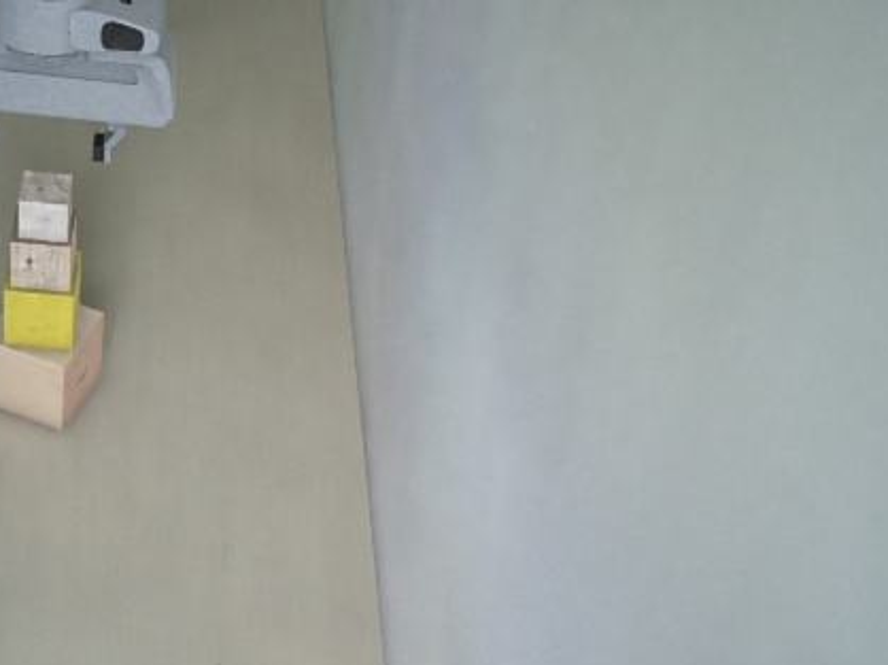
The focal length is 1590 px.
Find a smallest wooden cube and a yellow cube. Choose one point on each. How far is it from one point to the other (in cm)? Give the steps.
Smallest wooden cube: pixel (43, 213), depth ≈ 128.8 cm
Yellow cube: pixel (32, 326), depth ≈ 136.3 cm
Offset in the image plane ≈ 9.1 cm
Depth offset = 136.3 - 128.8 = 7.5 cm
Straight-line distance = √(offset in the image plane² + depth offset²) = √(9.1² + 7.5²) = 11.8 cm
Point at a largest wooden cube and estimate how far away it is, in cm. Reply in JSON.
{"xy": [69, 377], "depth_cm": 139.1}
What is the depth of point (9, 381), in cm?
140.5
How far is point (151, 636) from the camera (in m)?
1.28
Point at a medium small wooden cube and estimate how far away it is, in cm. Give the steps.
Position in the image: (47, 268)
Opposite edges: (10, 245), (75, 250)
Apparent size = √((75 - 10)² + (250 - 245)²) = 65 px
Physical size ≈ 5.3 cm
Depth = focal length · physical size / apparent size = 1590 · 5.3 / 65 = 129.6 cm
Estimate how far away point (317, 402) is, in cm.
149.2
